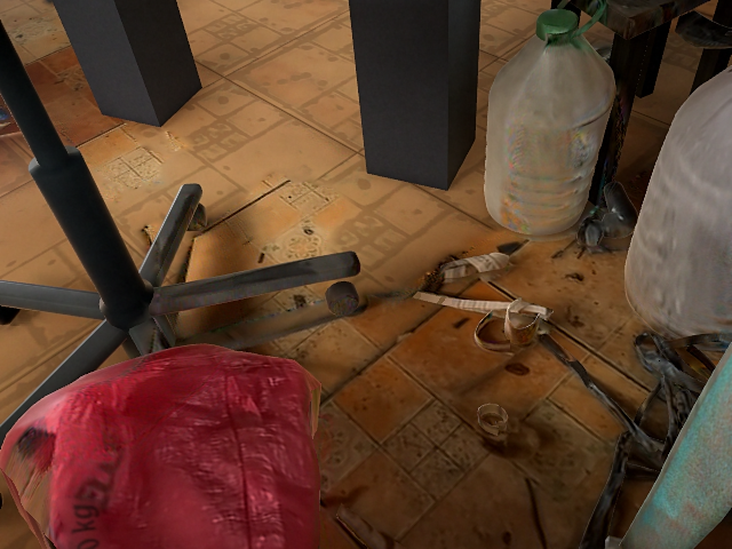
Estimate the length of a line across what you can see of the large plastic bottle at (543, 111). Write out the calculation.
Real span ~ 15.2 cm
Edge pixels: (488, 96), (605, 128)
Span in pixels = sqrt((605 - 488)**2 + (128 - 96)**2) = 121 px
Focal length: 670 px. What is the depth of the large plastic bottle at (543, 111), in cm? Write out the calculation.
Depth = focal length * real span / span in pixels = 670 * 15.2 / 121 = 84.2 cm
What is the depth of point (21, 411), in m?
0.74
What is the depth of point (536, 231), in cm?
95.6
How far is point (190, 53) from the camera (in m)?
1.27
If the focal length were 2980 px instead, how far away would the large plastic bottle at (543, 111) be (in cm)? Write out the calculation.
Depth = focal length * real span / span in pixels = 2980 * 15.2 / 121 = 374.3 cm
